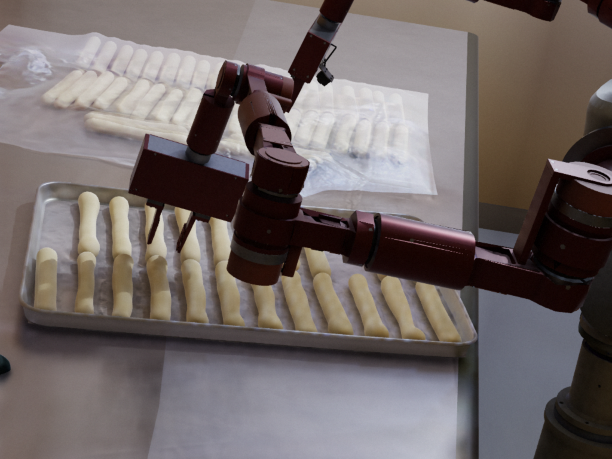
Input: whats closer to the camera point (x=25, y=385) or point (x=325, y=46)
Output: Point (x=25, y=385).
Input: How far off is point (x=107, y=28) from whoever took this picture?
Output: 3.31 m.
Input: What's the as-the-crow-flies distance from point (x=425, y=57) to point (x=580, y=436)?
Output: 1.55 m.
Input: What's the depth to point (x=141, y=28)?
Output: 3.34 m.
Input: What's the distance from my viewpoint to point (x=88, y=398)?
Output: 1.78 m.
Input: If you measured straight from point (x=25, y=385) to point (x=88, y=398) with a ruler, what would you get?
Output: 0.08 m.
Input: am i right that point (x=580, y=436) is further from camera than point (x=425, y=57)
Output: No.
